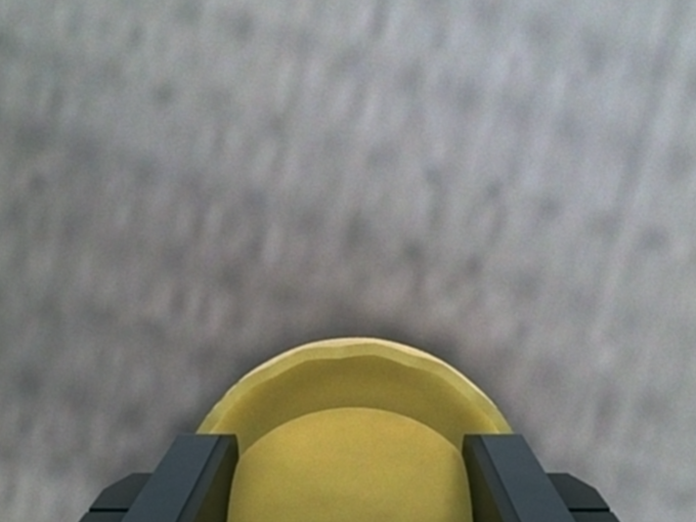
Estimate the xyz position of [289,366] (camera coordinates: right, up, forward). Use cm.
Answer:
(-0.7, -1.3, 11.2)

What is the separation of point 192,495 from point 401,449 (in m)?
0.026

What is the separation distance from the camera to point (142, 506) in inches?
3.37

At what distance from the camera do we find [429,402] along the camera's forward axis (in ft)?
0.416

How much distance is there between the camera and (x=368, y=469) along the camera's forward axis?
0.325 ft

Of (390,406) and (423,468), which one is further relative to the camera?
(390,406)

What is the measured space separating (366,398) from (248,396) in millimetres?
17

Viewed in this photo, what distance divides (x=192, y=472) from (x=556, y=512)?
0.038m

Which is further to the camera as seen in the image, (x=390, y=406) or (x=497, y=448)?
(x=390, y=406)

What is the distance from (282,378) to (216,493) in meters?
0.031

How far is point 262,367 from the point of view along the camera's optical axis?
0.113 m

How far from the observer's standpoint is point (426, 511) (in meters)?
0.098

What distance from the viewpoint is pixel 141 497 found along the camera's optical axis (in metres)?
0.088

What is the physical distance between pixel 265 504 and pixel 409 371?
3.3 cm

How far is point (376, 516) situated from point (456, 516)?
0.010 metres

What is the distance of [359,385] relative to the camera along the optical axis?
0.127 metres

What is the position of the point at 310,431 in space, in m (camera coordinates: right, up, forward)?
(-0.004, -0.020, 0.106)

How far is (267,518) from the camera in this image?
0.098 m

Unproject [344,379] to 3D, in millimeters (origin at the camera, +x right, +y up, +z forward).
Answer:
(0, -17, 127)

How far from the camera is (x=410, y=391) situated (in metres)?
0.127
